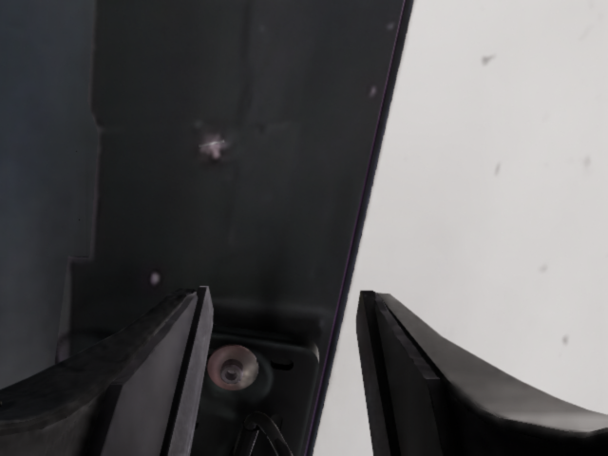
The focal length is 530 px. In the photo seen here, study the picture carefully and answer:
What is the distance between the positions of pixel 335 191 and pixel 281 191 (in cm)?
2.6

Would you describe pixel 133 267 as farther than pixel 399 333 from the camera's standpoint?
Yes

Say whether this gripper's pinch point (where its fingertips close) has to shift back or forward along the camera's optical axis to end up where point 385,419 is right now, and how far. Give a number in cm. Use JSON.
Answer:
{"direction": "back", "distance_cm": 2.8}

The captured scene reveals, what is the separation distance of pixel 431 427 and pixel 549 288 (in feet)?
0.71

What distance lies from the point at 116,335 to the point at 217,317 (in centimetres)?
17.2

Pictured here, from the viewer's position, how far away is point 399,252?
26.6 cm

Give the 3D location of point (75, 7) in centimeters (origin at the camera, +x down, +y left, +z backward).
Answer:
(-9.5, 9.8, -22.9)

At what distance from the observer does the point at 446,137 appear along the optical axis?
24.9 centimetres

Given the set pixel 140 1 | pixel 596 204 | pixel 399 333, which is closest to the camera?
pixel 399 333

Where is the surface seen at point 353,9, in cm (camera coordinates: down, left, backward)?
(-9.4, -2.1, -22.9)

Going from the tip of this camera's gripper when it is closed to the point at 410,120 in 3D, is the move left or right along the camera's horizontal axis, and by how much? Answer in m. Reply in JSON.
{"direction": "right", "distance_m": 0.055}

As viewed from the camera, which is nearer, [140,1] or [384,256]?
[140,1]

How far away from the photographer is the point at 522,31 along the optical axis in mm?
236

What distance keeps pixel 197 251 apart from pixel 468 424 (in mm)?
202

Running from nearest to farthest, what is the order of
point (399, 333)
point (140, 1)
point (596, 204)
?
point (399, 333)
point (140, 1)
point (596, 204)

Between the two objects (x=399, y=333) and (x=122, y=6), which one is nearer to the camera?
(x=399, y=333)

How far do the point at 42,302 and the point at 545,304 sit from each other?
257 mm

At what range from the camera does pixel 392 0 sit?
0.23 metres

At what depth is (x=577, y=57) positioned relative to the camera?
0.785ft

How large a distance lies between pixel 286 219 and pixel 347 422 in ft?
0.40

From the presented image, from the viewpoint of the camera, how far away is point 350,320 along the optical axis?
10.93 inches

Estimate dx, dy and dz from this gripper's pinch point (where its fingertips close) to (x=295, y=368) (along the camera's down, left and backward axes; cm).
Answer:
(5.1, -0.2, -11.2)

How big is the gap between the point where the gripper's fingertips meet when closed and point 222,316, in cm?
14.0

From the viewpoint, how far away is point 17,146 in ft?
0.81

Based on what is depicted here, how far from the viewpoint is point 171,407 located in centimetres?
11.4

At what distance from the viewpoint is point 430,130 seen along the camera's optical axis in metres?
0.25

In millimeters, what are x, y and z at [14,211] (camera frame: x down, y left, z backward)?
(-8, 138, -256)
